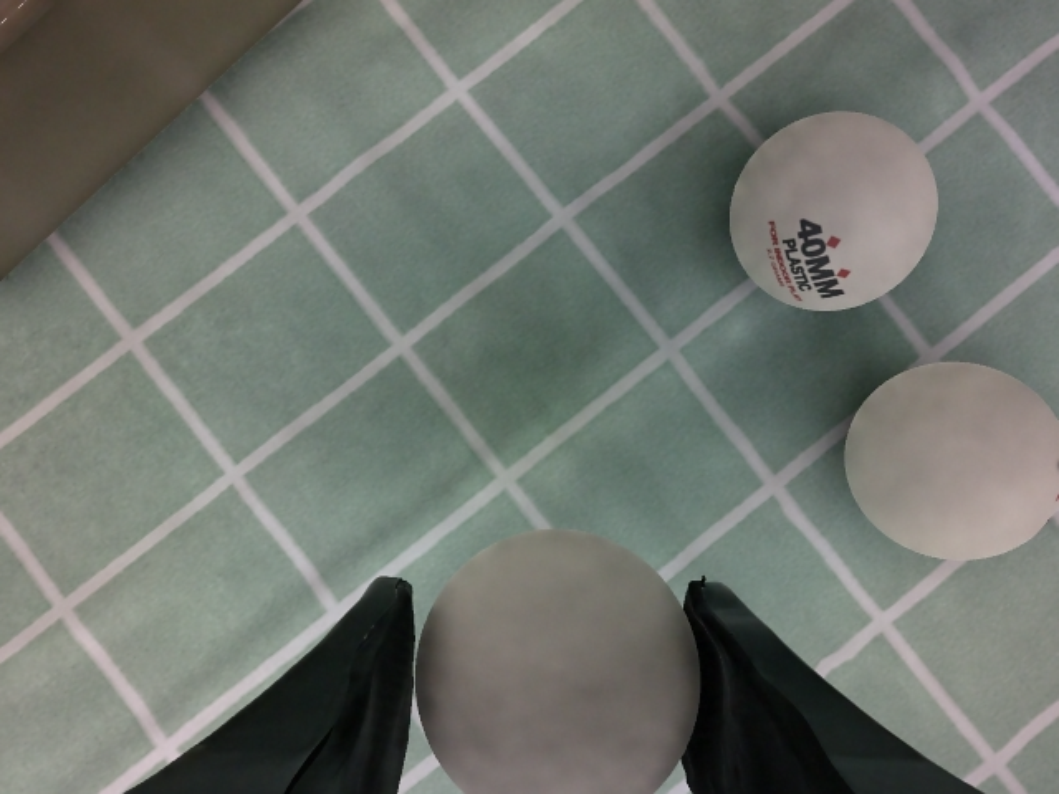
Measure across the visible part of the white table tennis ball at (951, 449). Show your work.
Physical size ~ 3.8 cm
Edges: (951, 362), (951, 558)
Size in pixels = 558 - 362 = 196 px
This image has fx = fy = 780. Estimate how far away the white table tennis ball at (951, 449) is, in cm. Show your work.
Distance = focal length * physical size / size in pixels = 780 * 3.8 / 196 = 15.1 cm
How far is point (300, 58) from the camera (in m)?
0.183
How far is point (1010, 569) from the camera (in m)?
0.178
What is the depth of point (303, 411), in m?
0.179
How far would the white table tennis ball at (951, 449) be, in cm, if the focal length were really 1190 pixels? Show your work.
Distance = focal length * physical size / size in pixels = 1190 * 3.8 / 196 = 23.1 cm
